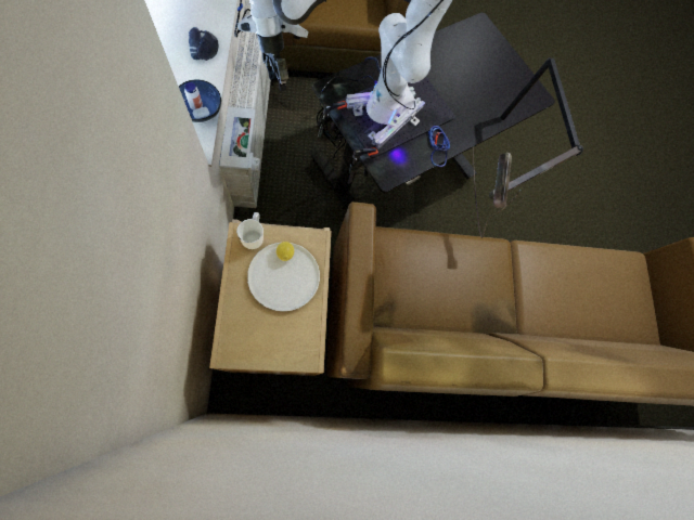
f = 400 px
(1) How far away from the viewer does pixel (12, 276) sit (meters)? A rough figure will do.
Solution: About 0.5 meters.
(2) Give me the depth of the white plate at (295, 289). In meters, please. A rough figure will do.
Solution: About 1.5 meters.
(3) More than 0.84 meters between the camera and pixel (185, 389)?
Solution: Yes.
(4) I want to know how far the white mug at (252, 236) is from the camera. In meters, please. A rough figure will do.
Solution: About 1.5 meters.
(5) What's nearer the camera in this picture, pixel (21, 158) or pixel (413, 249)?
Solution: Pixel (21, 158).
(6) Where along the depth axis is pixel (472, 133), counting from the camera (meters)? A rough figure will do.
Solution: About 1.8 meters.
